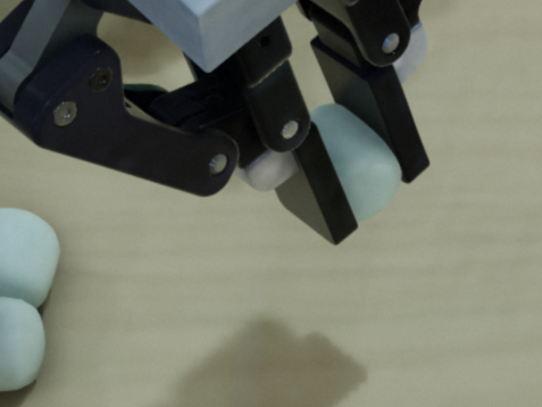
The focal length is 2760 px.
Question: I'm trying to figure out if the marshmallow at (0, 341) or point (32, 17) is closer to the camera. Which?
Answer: point (32, 17)

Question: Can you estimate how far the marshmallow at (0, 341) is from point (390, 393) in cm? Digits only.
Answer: 9.8

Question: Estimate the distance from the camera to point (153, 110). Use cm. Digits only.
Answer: 59.0

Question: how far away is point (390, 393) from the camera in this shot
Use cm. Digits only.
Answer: 66.0

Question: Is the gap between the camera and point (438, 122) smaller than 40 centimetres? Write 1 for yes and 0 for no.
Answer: 0

